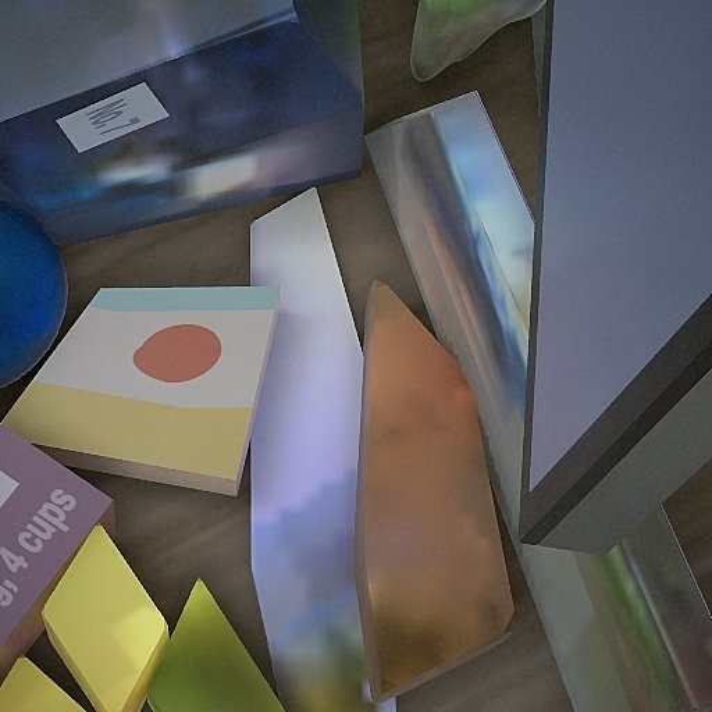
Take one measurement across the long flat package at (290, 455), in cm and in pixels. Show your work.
Physical span ≈ 3.5 cm
Edges: (250, 459), (358, 449)
Apparent span = √((358 - 250)² + (459 - 449)²) = 108 px
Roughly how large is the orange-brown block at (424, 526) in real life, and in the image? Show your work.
Physical span ≈ 12.3 cm
Edges: (392, 292), (445, 671)
Apparent span = √((445 - 392)² + (671 - 292)²) = 383 px
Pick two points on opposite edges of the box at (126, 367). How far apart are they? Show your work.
Physical span ≈ 6.7 cm
Edges: (51, 354), (260, 392)
Apparent span = √((260 - 51)² + (392 - 354)²) = 212 px
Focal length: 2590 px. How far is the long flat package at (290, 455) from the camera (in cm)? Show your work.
Depth = focal length · physical span / apparent span = 2590 · 3.5 / 108 = 83.9 cm
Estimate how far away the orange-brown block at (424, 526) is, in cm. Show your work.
Depth = focal length · physical span / apparent span = 2590 · 12.3 / 383 = 83.2 cm
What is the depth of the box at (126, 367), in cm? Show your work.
Depth = focal length · physical span / apparent span = 2590 · 6.7 / 212 = 81.9 cm
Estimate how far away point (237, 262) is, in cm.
84.6
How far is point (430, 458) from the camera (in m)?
0.803
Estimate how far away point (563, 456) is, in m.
0.645
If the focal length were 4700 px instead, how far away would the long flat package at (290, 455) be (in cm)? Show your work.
Depth = focal length · physical span / apparent span = 4700 · 3.5 / 108 = 152.3 cm
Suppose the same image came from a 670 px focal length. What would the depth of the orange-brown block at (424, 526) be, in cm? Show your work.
Depth = focal length · physical span / apparent span = 670 · 12.3 / 383 = 21.5 cm
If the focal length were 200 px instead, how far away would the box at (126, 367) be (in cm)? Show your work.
Depth = focal length · physical span / apparent span = 200 · 6.7 / 212 = 6.3 cm
